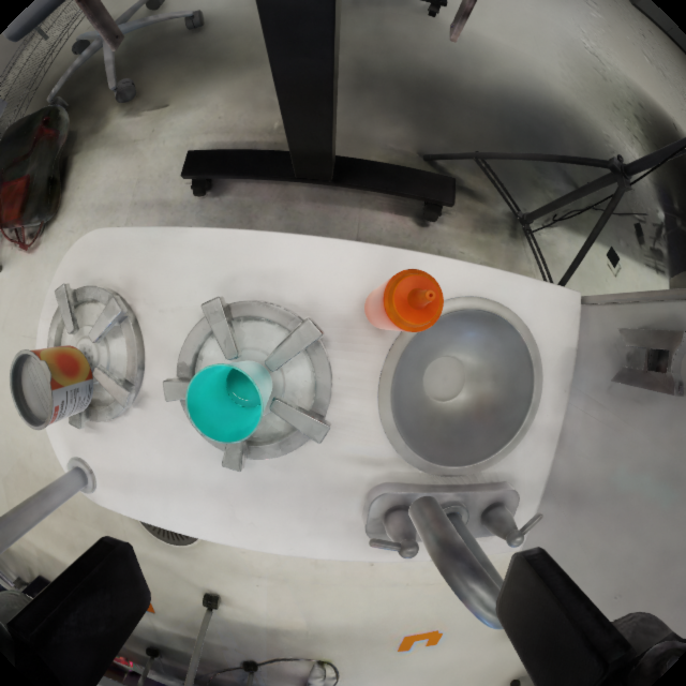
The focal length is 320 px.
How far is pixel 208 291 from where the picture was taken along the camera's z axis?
24.7 centimetres

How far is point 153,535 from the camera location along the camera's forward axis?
70.8 cm

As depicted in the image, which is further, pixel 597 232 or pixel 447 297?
pixel 597 232

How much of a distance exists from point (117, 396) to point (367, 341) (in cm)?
22.0

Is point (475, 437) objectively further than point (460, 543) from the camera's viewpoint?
Yes

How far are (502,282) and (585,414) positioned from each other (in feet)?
0.51

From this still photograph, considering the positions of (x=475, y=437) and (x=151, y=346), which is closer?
(x=151, y=346)

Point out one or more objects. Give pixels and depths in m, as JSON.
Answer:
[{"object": "teal cup", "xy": [215, 388], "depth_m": 0.214}, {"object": "peach can", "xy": [73, 366], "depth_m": 0.198}, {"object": "sink bowl", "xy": [442, 375], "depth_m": 0.323}, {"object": "office chair", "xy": [123, 88], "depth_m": 0.560}, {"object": "faucet handle", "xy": [397, 531], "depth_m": 0.222}, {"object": "backpack", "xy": [25, 206], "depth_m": 0.511}]

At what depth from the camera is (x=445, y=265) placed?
25.5 centimetres

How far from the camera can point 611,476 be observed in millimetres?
189

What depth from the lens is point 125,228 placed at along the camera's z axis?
0.781 feet

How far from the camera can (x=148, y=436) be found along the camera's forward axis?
0.823 feet

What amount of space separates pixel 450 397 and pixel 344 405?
133mm

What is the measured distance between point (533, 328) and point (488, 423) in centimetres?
10.8

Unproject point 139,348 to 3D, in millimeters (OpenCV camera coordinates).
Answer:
(-177, 5, 239)

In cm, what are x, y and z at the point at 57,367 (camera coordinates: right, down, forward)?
(-22.5, 1.9, 17.9)

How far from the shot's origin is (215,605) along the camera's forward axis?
694 mm

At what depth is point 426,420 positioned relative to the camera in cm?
31.2
